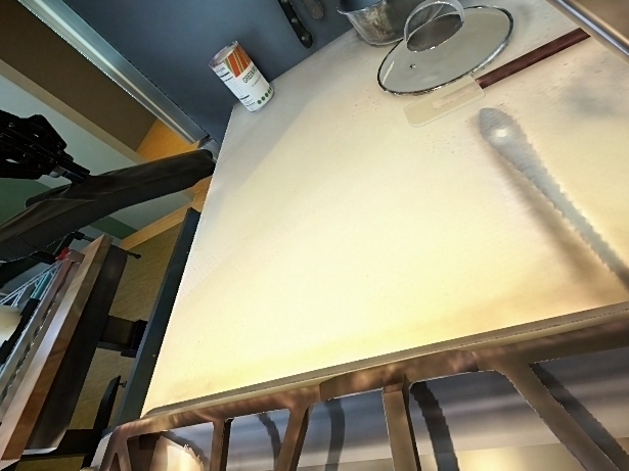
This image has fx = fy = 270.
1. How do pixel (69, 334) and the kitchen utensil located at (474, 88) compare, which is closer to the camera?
The kitchen utensil located at (474, 88).
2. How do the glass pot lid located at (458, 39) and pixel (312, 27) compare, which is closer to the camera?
The glass pot lid located at (458, 39).
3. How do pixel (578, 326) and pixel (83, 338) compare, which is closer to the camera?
Pixel (578, 326).
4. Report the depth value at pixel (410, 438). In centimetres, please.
Approximately 13.4 cm.
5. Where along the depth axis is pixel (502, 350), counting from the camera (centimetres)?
Approximately 12.6 cm.
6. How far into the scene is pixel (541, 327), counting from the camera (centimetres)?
Approximately 14.3 cm.
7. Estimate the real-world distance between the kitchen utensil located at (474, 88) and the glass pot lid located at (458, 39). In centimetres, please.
Approximately 7.9 cm.
